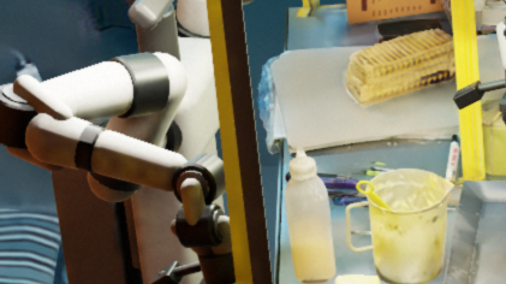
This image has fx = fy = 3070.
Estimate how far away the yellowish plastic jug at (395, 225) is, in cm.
494.9
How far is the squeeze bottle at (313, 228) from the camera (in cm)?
492.6
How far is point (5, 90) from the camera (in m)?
4.20
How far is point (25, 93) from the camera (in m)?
4.18
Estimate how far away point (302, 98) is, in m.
5.39
